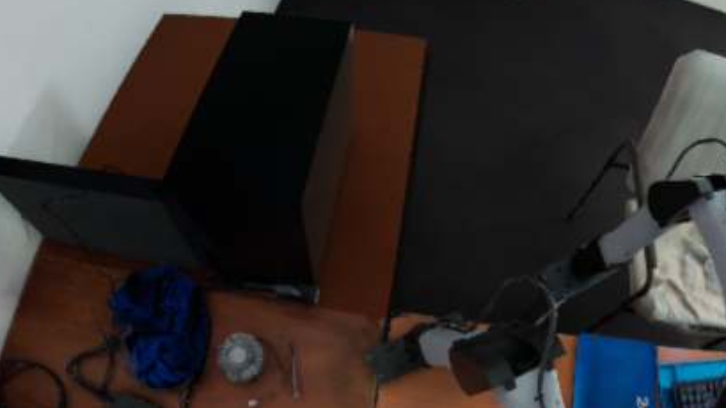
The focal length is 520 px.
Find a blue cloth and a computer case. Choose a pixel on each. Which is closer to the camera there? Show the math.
Blue cloth: pixel (155, 336), depth ≈ 88.4 cm
Computer case: pixel (272, 176), depth ≈ 73.7 cm
Compare the depths: 73.7 < 88.4
Closer: computer case
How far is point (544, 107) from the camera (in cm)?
225.7
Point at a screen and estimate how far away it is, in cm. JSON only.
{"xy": [141, 215], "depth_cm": 81.0}
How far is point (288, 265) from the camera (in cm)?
91.7
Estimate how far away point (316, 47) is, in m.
0.876
